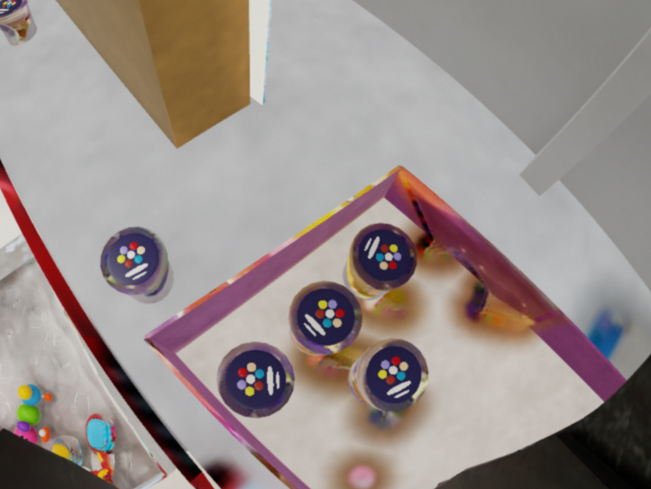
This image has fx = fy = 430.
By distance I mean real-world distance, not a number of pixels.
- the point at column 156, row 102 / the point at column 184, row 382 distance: 0.220 metres
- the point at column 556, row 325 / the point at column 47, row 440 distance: 0.555 metres
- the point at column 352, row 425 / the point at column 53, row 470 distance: 0.263 metres
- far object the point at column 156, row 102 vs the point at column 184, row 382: the point at column 156, row 102
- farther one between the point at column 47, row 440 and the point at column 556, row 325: the point at column 47, row 440
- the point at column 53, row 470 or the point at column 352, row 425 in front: the point at column 53, row 470
